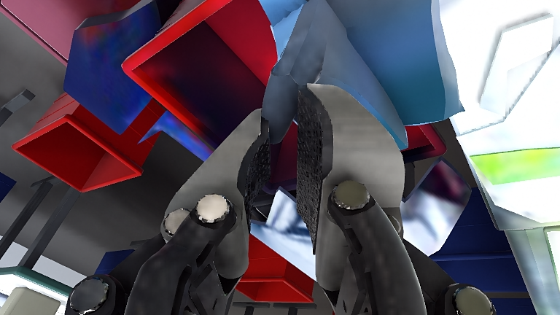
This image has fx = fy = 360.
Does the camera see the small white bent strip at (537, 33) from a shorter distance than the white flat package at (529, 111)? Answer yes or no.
yes
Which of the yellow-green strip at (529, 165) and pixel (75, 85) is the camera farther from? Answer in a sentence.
When the yellow-green strip at (529, 165) and pixel (75, 85) are compared by camera distance, the farther is pixel (75, 85).
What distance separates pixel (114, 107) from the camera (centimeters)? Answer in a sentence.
The camera is separated from pixel (114, 107) by 89.8 cm.
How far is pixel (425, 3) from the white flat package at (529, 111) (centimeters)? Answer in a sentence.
The white flat package at (529, 111) lies at a distance from pixel (425, 3) of about 26.1 cm.
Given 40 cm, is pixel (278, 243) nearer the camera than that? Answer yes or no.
no
